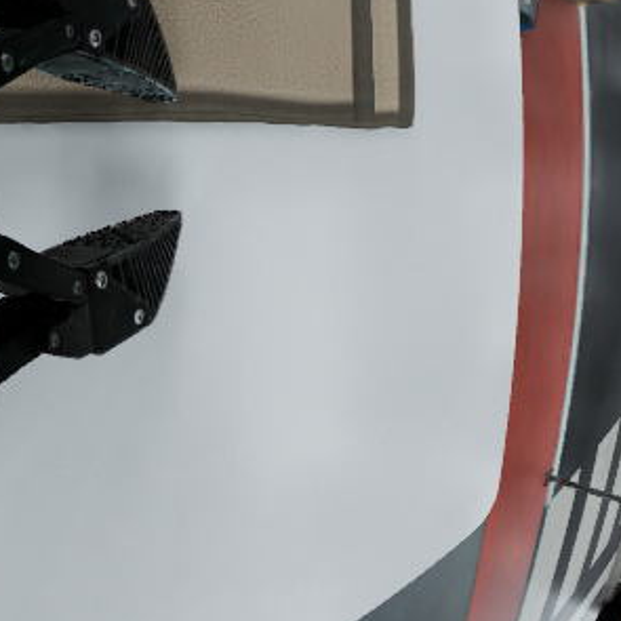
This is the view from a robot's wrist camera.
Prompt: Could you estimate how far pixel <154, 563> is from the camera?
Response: 27.6 cm

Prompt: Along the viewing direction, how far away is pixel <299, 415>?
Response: 32.1 cm

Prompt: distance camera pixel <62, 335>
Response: 11.8 cm

